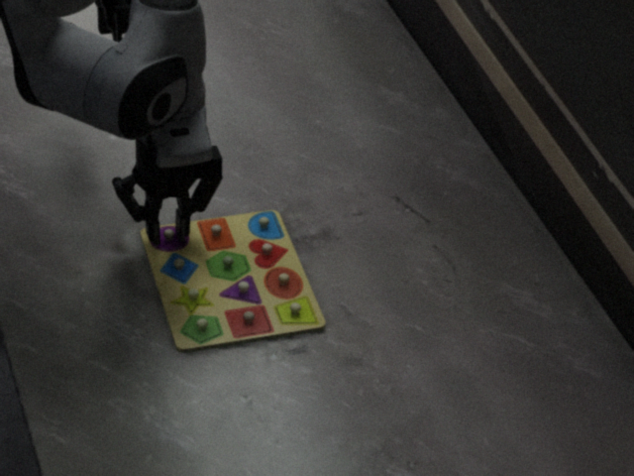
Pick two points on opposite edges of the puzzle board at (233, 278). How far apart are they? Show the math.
Actual span ≈ 18.1 cm
Opposite edges: (157, 291), (303, 268)
Span in pixels = √((303 − 157)² + (291 − 268)²) = 148 px
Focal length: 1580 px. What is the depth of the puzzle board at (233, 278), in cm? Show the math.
Distance from the camera = focal length × actual span ÷ span in pixels = 1580 × 18.1 ÷ 148 = 193.2 cm
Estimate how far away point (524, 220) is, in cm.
203.4
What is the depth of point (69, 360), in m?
1.794
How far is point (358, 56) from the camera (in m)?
2.310
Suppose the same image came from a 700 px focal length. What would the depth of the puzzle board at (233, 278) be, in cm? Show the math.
Distance from the camera = focal length × actual span ÷ span in pixels = 700 × 18.1 ÷ 148 = 85.6 cm
